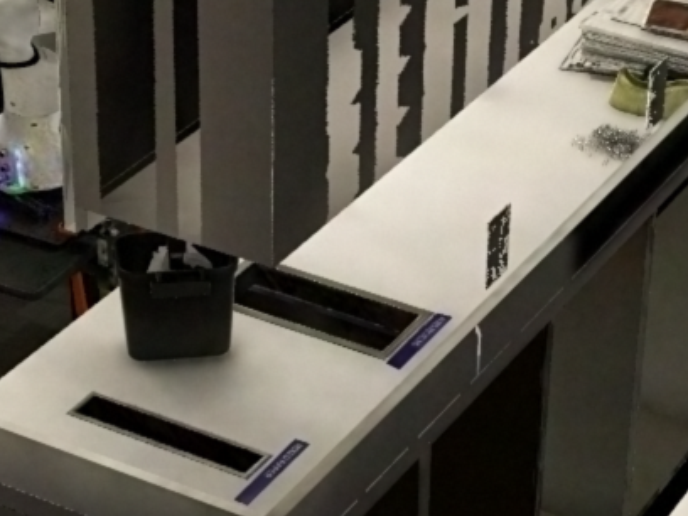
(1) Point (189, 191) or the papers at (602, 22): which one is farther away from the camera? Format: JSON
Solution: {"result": "papers at (602, 22)"}
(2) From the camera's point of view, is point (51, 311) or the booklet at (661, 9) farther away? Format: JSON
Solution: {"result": "point (51, 311)"}
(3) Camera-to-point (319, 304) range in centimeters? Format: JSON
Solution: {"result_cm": 393}
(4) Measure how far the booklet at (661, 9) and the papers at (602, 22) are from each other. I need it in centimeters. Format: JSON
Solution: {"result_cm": 12}
